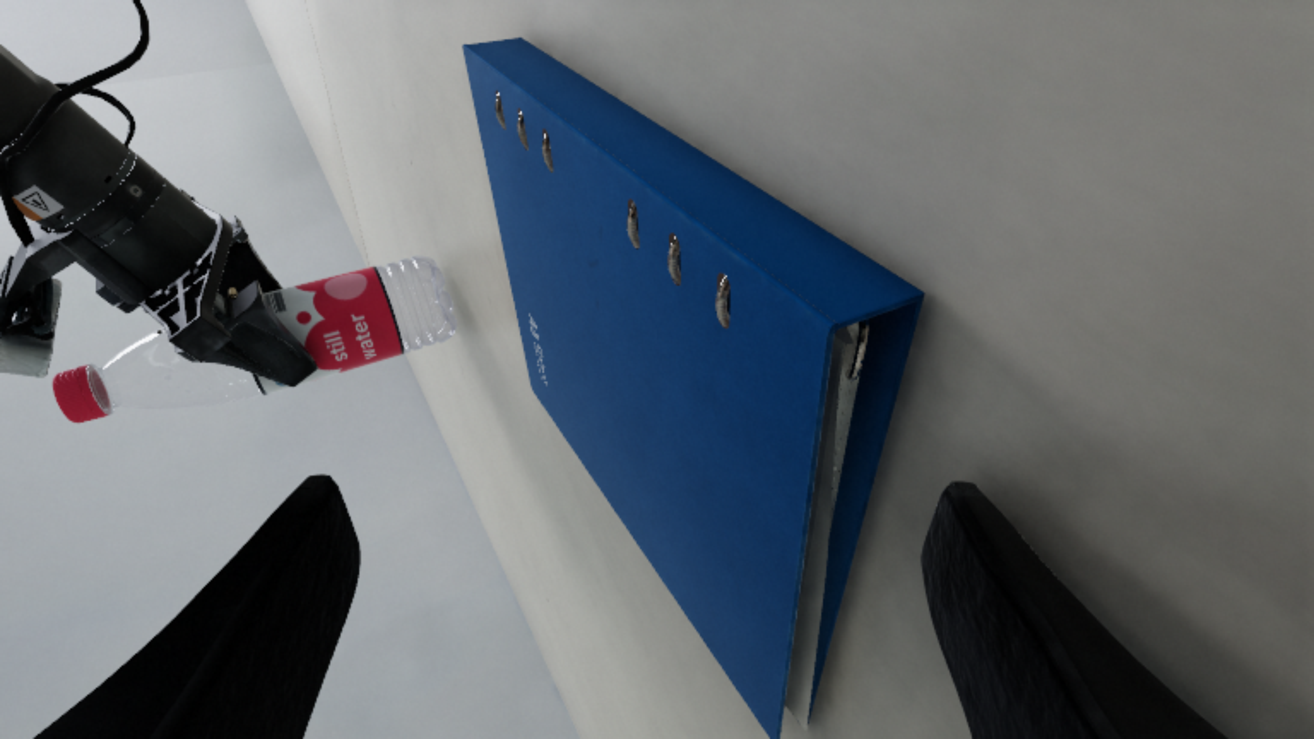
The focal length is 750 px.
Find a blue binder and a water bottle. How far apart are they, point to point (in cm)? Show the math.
Blue binder: at (770, 336), depth: about 13.8 cm
Water bottle: at (370, 322), depth: about 47.6 cm
Offset in the image plane: about 20.5 cm
Depth offset = 47.6 - 13.8 = 33.8 cm
Total distance = sqrt(offset in the image plane^2 + depth offset^2) = sqrt(20.5^2 + 33.8^2) = 39.5 cm
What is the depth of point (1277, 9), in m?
0.08
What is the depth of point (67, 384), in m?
0.43
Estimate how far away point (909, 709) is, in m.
0.17
